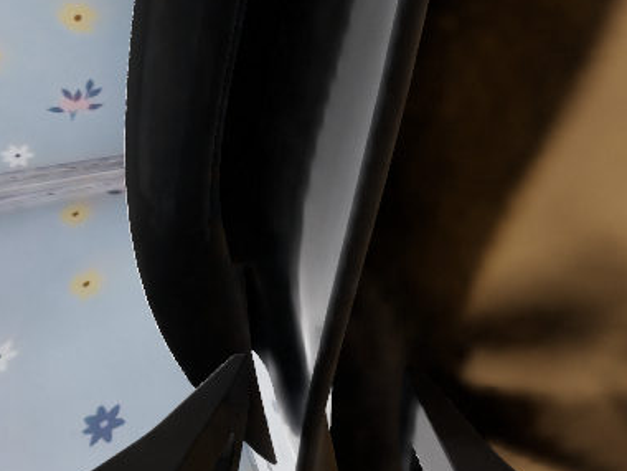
- tool-frame planar TCP move to point (174, 261): Left by 34 millimetres; up by 21 millimetres
- shift to point the gripper at point (141, 209): Left by 38 millimetres; up by 35 millimetres
- end effector approach distance point (141, 209): 10 millimetres
- shift to point the gripper at point (259, 118): Left by 24 millimetres; up by 37 millimetres
- remaining stroke from the fingertips to point (259, 118): 77 millimetres
